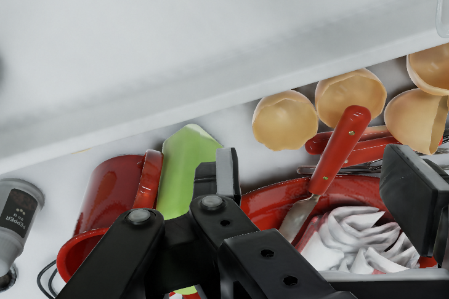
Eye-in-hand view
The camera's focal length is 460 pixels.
How far must you still advance to be level with point [29, 154]? [inches] Roughly is fine.

6

Sighting down the gripper, is the red handled utensil at [353, 115] within 1 in of that line? Yes or no?

no

How much space is there between your fingertips and the eggshell at [275, 112]? [inches] Roughly is fine.

7

Quick sanity check: is point [366, 160] closer than 3.6 in to the end effector tips? Yes or no?

no

Robot, how far forward along the tool axis is the red handled utensil at [353, 115] from your fingertips? [inches] Roughly is fine.

4

Compute the distance between the fingertips and point [208, 65]. [inches] Roughly is fine.

6

Left or right of the claw is point [29, 154]?

left

